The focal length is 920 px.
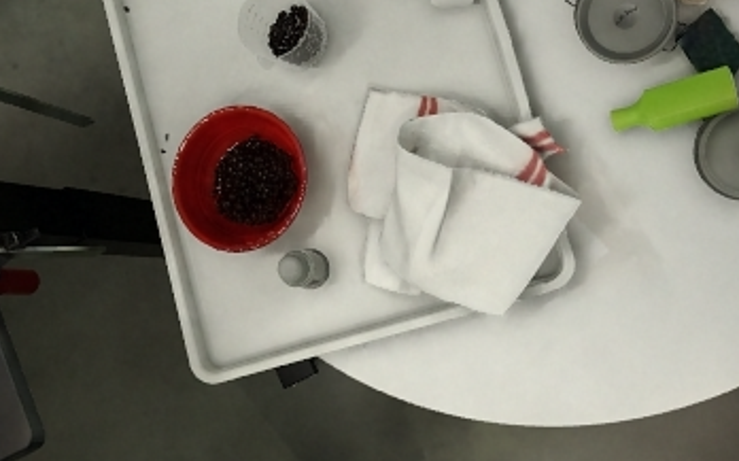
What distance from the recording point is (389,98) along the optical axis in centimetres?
101.9

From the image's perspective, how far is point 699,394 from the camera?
3.055 feet

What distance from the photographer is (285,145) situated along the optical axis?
1047mm

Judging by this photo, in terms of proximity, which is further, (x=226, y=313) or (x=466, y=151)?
(x=226, y=313)

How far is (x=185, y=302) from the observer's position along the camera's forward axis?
1.058 m

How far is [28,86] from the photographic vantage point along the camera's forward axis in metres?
2.008

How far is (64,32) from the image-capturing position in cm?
199.0

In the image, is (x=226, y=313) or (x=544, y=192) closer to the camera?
(x=544, y=192)

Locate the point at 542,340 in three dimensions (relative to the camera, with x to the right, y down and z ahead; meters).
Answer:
(0.182, 0.116, 0.975)

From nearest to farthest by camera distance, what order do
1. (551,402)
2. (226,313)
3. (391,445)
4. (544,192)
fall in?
(544,192)
(551,402)
(226,313)
(391,445)

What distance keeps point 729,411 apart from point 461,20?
95.2 cm

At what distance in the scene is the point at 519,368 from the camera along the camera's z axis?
980mm

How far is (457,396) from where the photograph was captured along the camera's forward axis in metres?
0.996

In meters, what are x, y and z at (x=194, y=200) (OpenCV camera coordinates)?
(-0.201, -0.034, 1.051)

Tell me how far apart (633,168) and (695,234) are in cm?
9.0

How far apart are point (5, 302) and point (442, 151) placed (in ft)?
4.511

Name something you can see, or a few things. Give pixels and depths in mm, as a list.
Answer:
- green bottle [650,107]: 926 mm
- white towel [421,171]: 919 mm

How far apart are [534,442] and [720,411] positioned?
1.069 ft
